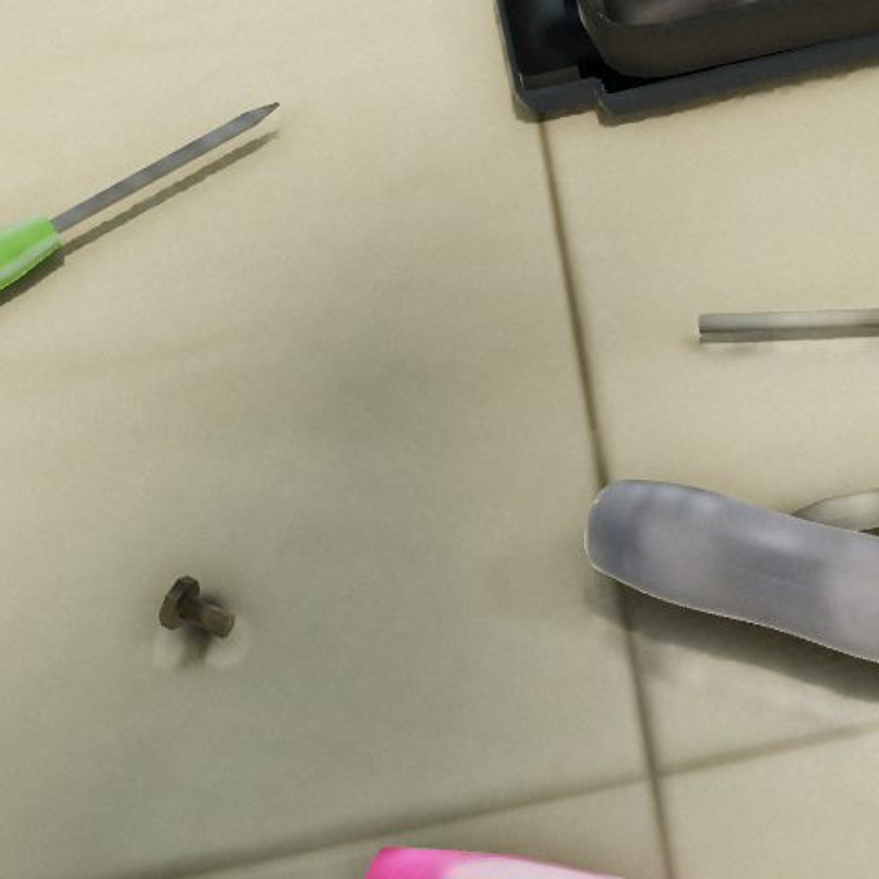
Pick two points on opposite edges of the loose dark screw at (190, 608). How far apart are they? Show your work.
Actual size ~ 1.2 cm
Opposite edges: (164, 595), (232, 629)
Size in the image = sqrt((232 - 164)**2 + (629 - 595)**2) = 76 px
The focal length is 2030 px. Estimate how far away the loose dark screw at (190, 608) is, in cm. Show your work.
Distance = focal length * actual size / size in the image = 2030 * 1.2 / 76 = 32.1 cm
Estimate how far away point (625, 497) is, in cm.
30.2
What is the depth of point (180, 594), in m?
0.315
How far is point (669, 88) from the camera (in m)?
0.378
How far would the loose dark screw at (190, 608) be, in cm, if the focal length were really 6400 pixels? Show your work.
Distance = focal length * actual size / size in the image = 6400 * 1.2 / 76 = 101.1 cm
